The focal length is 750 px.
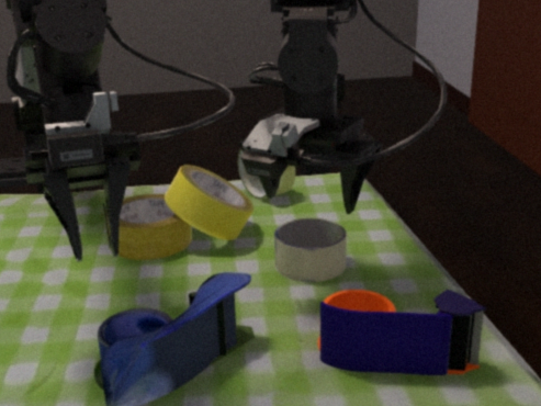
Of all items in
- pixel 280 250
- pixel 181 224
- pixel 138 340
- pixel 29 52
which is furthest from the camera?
pixel 29 52

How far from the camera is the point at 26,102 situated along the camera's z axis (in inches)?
43.58

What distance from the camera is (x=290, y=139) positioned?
0.735 metres

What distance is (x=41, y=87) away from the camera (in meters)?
0.693

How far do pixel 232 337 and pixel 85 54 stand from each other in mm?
303

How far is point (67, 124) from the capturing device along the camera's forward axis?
624 mm

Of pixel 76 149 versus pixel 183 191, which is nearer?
pixel 76 149

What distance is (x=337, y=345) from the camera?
70.0 centimetres

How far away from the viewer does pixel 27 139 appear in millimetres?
1177

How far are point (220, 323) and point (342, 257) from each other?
0.212 meters

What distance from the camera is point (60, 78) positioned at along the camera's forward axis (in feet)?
2.180

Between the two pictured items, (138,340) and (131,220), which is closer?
(138,340)

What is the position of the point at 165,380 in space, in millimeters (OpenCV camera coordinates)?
(-95, 160, 675)

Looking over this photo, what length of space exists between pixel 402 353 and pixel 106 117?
13.29 inches

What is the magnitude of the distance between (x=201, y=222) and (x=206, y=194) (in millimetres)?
34

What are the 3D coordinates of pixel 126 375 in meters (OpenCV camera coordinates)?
(-0.125, 0.150, 0.648)

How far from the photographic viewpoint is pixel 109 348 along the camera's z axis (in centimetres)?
64.3

